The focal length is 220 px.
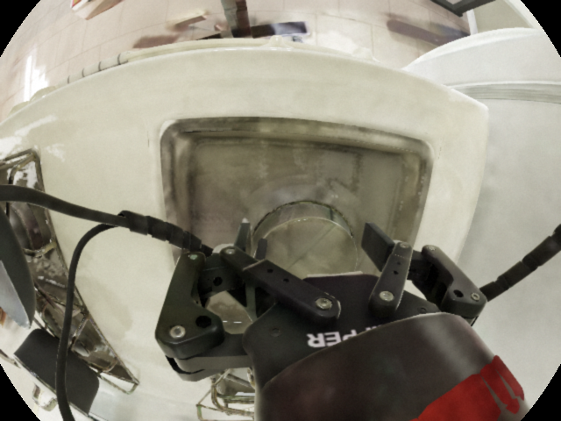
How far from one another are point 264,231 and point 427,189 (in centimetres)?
14.8

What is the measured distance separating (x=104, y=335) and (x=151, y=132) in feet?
1.010

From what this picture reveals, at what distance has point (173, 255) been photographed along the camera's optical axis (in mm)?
173

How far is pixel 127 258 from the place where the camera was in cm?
17.2

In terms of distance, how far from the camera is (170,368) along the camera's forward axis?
24.2cm

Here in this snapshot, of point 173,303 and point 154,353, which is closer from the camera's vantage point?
point 173,303

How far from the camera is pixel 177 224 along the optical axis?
165 millimetres

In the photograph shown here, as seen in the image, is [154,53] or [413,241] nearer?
[413,241]

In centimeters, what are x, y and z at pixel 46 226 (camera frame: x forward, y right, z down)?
(17.4, -31.2, 2.2)

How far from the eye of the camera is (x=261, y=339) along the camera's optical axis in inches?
2.44

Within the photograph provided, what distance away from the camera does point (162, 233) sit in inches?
4.64

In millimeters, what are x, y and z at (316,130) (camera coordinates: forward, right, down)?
(145, 25, -56)

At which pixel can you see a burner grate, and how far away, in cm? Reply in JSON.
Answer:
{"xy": [223, 408], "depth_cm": 17.4}

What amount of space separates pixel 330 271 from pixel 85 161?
23.5cm

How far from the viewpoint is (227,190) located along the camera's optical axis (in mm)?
178

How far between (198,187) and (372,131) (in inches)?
5.76

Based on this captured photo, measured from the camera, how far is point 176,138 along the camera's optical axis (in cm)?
14.3

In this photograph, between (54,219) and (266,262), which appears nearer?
(266,262)
